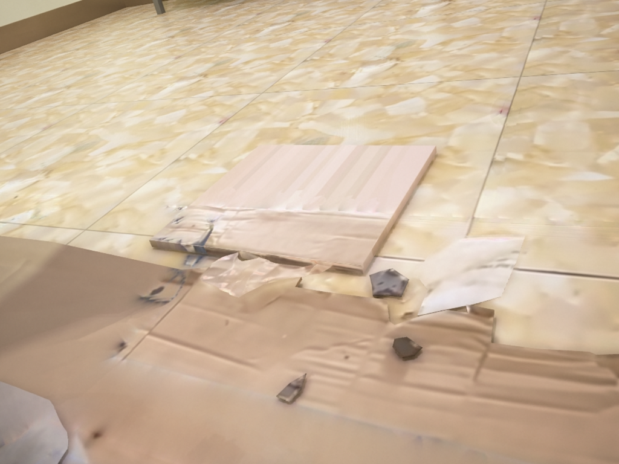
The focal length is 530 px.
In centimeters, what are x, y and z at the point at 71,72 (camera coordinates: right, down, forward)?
(-78.2, -52.5, 172.6)

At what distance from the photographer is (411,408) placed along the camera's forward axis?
14.24 inches

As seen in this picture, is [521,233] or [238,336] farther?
[521,233]

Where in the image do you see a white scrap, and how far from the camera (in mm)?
[491,264], 474 mm

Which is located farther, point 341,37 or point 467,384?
point 341,37

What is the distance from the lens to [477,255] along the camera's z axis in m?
0.490

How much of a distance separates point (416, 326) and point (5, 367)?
0.381m

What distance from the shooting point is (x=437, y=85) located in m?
0.901

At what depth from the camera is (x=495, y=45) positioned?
3.354 feet

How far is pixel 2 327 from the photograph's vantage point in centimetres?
55.0

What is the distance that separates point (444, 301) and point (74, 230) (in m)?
0.518

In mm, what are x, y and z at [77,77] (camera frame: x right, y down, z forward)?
(-724, -483, 1637)

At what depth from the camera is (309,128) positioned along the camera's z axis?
857mm

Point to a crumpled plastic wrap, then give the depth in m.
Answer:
(240,277), 0.528 m

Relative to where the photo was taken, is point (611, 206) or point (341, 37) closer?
point (611, 206)

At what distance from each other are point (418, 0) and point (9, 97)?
1252mm

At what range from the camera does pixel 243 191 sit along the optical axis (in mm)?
684

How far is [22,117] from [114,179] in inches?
26.64

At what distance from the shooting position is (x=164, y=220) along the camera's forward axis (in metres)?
0.688
